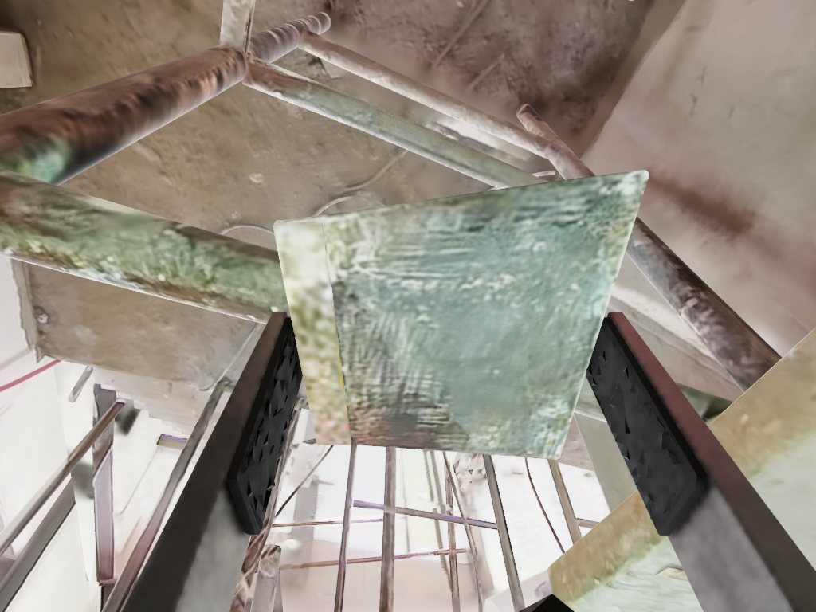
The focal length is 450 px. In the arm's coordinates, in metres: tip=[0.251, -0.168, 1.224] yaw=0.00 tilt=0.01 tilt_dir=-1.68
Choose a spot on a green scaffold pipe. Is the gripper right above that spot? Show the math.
Green scaffold pipe: pixel (60, 241)
Going straight down, the gripper lands at: (412, 24)
Error right in the image ≈ -0.173 m
Error up in the image ≈ -0.009 m
Image right, in the arm's axes = (cos(yaw), sin(yaw)) = (cos(0.00), sin(0.00)) = (1.000, 0.000)
Image up, in the arm's axes = (-sin(yaw), cos(yaw)) = (0.000, 1.000)
Move = error right × image right + error up × image up = -0.173 × (1.000, 0.000) + (-0.009) × (0.000, 1.000) = (-0.173, -0.009) m
Goal = tip + move = (0.251, -0.168) + (-0.173, -0.009) = (0.078, -0.177) m
Length of the move = √((-0.173)² + (-0.009)²) = 0.173 m
Lined up (within 0.02 m)? 0.173 ≥ 0.02, so no
